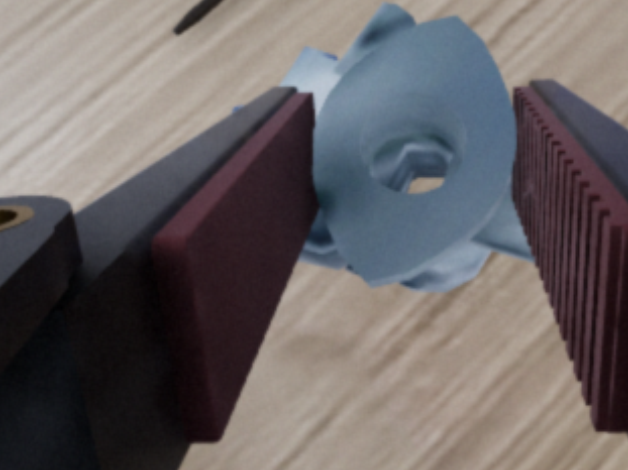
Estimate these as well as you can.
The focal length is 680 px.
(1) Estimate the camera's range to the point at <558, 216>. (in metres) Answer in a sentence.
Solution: The depth is 0.077 meters.
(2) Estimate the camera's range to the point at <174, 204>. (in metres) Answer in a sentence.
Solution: The depth is 0.066 meters.
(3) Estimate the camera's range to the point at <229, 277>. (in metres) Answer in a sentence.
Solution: The depth is 0.071 meters.
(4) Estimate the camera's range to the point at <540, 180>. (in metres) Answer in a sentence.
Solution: The depth is 0.090 meters.
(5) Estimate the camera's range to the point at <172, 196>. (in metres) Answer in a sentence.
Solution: The depth is 0.068 meters.
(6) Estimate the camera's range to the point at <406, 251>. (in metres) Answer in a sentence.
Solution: The depth is 0.113 meters.
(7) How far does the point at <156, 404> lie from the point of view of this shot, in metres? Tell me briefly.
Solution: About 0.061 meters from the camera.
